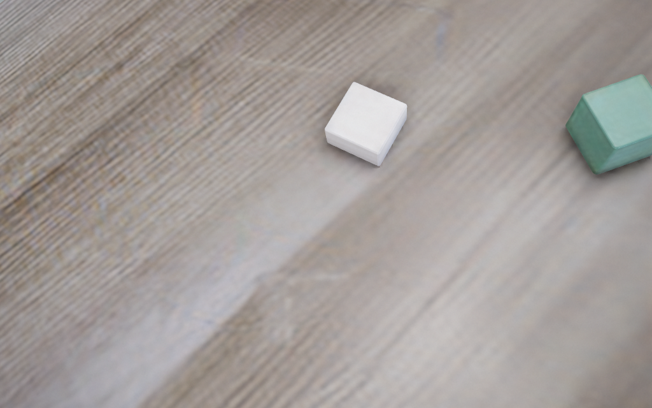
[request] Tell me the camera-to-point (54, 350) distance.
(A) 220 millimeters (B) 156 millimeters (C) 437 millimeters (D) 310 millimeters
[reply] D
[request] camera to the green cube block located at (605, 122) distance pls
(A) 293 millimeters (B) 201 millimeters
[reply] A
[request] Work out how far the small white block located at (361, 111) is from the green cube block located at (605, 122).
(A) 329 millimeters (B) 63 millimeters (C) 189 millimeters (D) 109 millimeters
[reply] D
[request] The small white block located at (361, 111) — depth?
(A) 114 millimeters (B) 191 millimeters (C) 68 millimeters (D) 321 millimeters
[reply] D
